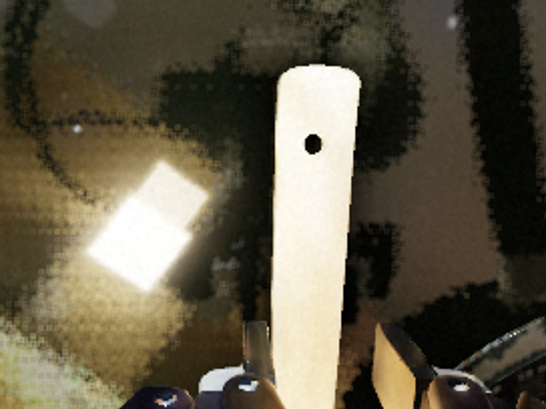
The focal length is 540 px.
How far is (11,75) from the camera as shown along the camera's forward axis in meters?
0.170

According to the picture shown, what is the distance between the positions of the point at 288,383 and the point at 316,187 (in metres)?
0.069

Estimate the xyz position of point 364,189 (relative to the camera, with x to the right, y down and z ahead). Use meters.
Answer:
(0.030, -0.004, 0.184)

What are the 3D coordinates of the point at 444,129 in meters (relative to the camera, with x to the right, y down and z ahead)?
(0.055, -0.023, 0.183)

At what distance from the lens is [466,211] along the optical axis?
0.189 meters

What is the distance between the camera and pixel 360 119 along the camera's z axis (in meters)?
0.181

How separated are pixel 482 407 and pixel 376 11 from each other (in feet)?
0.394

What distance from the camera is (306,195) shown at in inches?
6.84

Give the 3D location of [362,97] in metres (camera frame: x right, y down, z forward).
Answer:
(0.028, -0.033, 0.180)

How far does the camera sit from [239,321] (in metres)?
0.188

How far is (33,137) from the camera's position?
173 millimetres

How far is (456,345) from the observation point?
19.7cm

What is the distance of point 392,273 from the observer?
0.624 ft

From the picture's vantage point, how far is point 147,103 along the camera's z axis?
17.5cm
